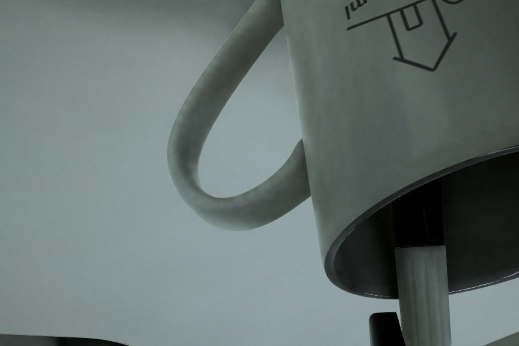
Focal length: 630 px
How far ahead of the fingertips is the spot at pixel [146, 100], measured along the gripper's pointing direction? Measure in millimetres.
That'd be 129 millimetres.

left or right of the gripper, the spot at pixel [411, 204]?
Should be left.

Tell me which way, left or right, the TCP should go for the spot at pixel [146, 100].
Left, I think.

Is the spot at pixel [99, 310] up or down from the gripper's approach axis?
Go down.

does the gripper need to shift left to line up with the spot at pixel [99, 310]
yes

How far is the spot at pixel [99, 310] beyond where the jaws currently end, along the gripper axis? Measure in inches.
It's 11.8 inches.

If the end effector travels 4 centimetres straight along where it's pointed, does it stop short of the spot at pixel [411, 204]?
no

